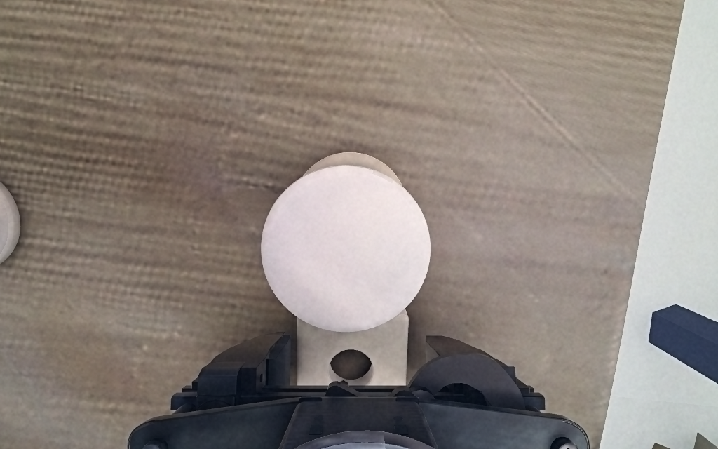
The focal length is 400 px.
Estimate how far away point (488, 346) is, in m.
0.17
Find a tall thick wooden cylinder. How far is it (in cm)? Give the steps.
Position in the image: (369, 240)
Edge pixels: (260, 248), (430, 248)
Size in the image = 430 − 260 = 170 px
Actual size ≈ 2.9 cm
Depth = focal length × actual size ÷ size in the image = 400 × 2.9 ÷ 170 = 6.8 cm
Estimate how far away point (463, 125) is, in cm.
15.6
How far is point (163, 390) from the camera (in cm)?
17.0
